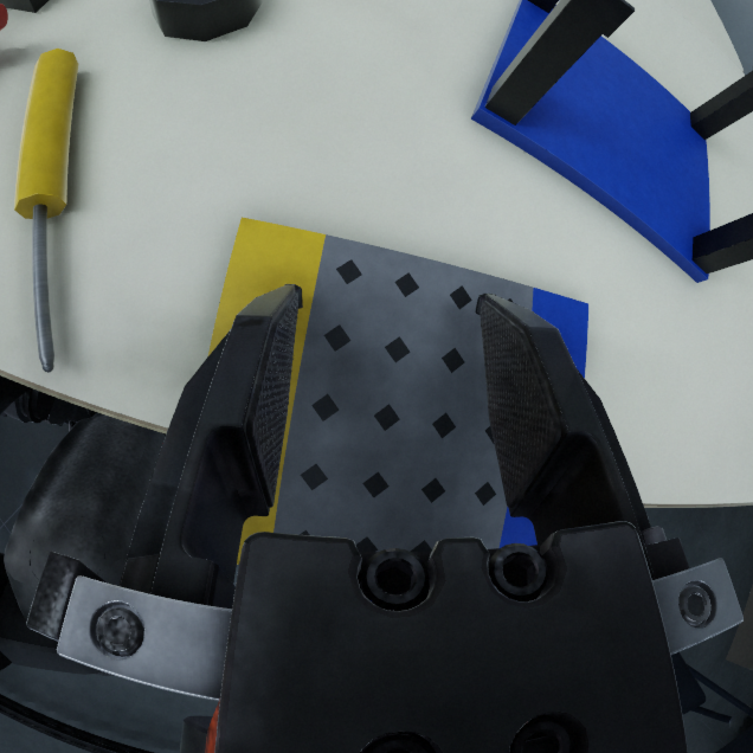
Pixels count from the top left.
Query: Looking at this photo, what's the depth of the weight @ (x=221, y=6)? Use m.
Result: 0.118
Query: How much further along its pointing direction must the tool tip go to reach the level of the blue stand @ (x=636, y=140)? Use m.
Result: 0.099
Query: How far away along the pointing direction is the spot at (x=231, y=49) from the gripper fingertips? Use m.
Result: 0.085
